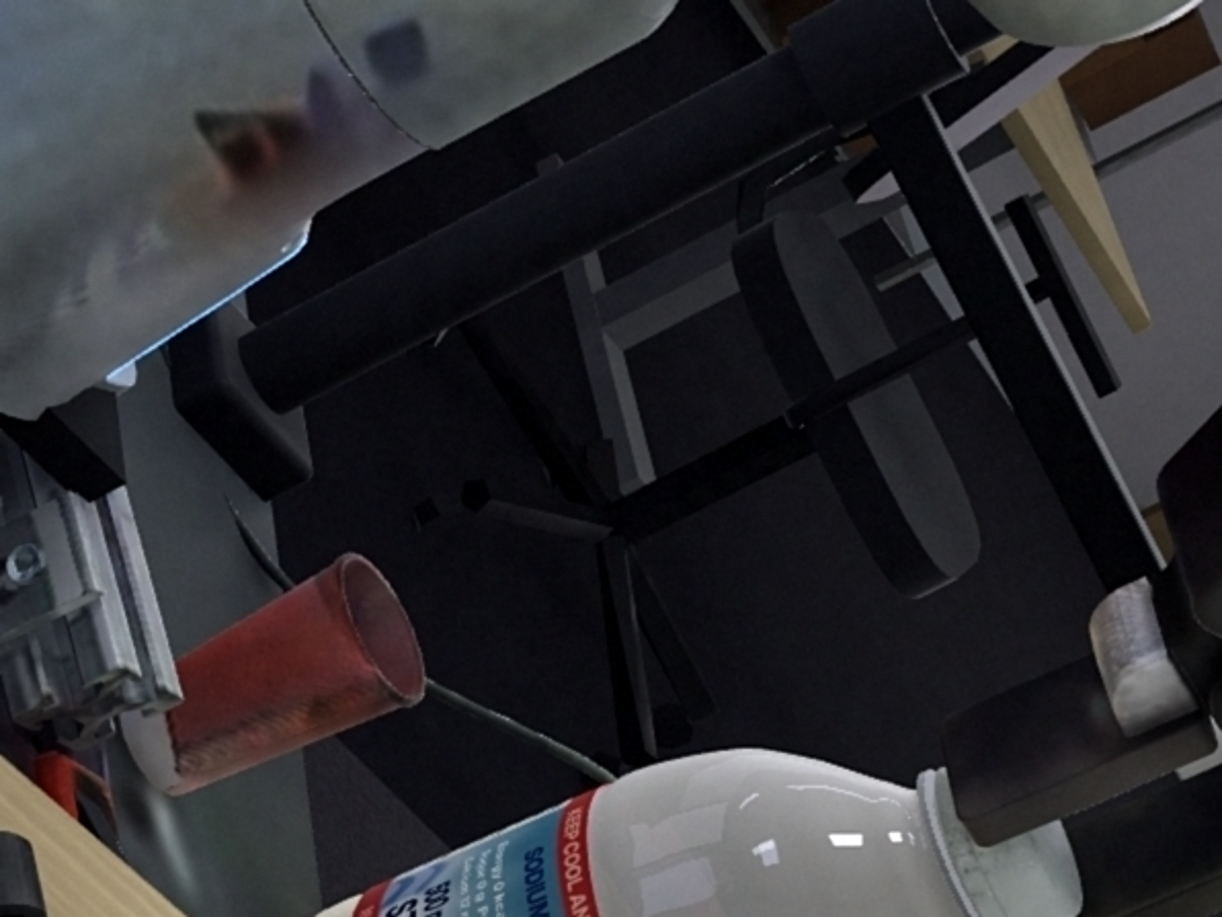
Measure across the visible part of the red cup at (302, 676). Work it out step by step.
True span ≈ 9.8 cm
Edge pixels: (145, 776), (405, 612)
Span in pixels = √((405 - 145)² + (776 - 612)²) = 307 px
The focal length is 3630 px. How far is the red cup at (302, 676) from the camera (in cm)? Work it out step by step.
Depth = focal length · true span / span in pixels = 3630 · 9.8 / 307 = 115.9 cm
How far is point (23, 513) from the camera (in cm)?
108.1
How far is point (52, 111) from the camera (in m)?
0.965
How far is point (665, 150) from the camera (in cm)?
129.5
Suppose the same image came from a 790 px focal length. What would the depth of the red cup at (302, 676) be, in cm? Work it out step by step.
Depth = focal length · true span / span in pixels = 790 · 9.8 / 307 = 25.2 cm
